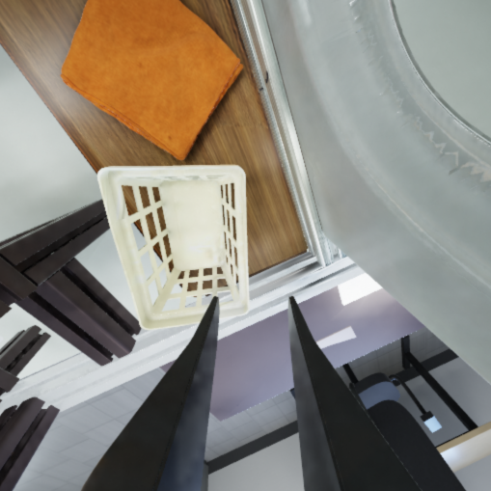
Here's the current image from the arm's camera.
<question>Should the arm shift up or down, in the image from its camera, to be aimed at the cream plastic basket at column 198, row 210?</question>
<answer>up</answer>
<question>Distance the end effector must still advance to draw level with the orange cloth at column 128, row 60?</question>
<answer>9.4 centimeters</answer>
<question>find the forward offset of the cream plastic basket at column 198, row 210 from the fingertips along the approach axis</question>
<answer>10.9 centimeters</answer>
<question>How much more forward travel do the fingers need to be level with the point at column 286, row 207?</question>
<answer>13.0 centimeters</answer>
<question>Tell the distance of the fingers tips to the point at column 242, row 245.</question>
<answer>6.5 centimeters</answer>
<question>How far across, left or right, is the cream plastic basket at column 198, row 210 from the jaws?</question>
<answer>6.3 centimeters left</answer>
